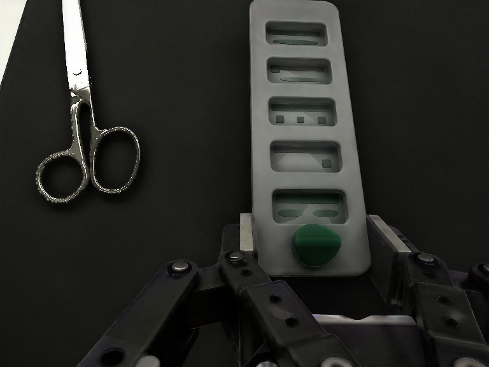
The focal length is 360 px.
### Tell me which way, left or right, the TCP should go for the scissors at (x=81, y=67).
left

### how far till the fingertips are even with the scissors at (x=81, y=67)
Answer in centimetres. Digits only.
5.9

